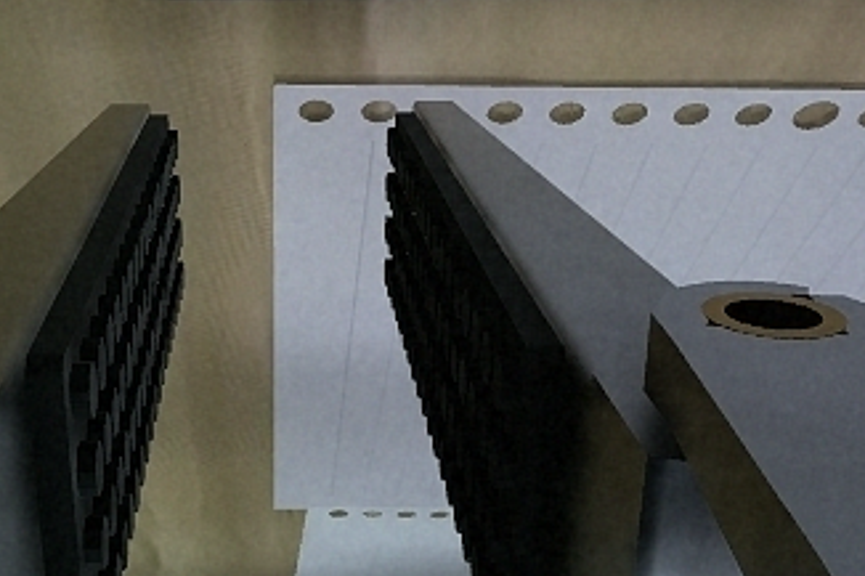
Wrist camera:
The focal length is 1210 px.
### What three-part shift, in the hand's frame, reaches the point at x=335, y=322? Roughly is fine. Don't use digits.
Right by one centimetre, down by five centimetres, forward by ten centimetres

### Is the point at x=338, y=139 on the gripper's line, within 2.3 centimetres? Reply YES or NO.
YES

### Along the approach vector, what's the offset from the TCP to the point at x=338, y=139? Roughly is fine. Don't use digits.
Six centimetres

